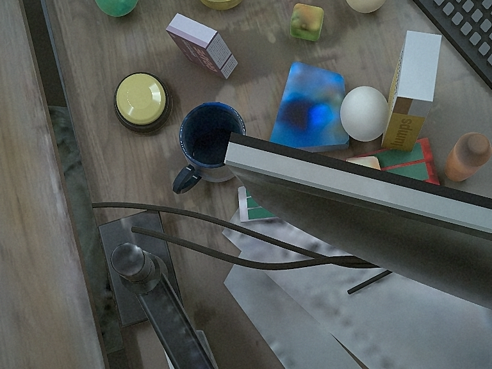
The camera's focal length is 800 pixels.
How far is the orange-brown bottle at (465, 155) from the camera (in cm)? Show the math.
Real size ~ 4.1 cm
Opposite edges: (454, 144), (479, 169)
Size in the image = sqrt((479 - 454)**2 + (169 - 144)**2) = 35 px
Depth = focal length * real size / size in the image = 800 * 4.1 / 35 = 93.7 cm
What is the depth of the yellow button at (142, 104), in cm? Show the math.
Real size ~ 8.4 cm
Opposite edges: (132, 73), (152, 133)
Size in the image = sqrt((152 - 132)**2 + (133 - 73)**2) = 63 px
Depth = focal length * real size / size in the image = 800 * 8.4 / 63 = 106.7 cm
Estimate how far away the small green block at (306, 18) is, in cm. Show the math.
Real size ~ 4.8 cm
Opposite edges: (303, 39), (309, 5)
Size in the image = sqrt((309 - 303)**2 + (39 - 5)**2) = 35 px
Depth = focal length * real size / size in the image = 800 * 4.8 / 35 = 109.7 cm
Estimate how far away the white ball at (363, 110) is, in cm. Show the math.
Real size ~ 6.9 cm
Opposite edges: (359, 140), (368, 86)
Size in the image = sqrt((368 - 359)**2 + (140 - 86)**2) = 55 px
Depth = focal length * real size / size in the image = 800 * 6.9 / 55 = 100.4 cm
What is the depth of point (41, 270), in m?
0.978
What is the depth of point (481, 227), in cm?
54.8
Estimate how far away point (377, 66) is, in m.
1.080
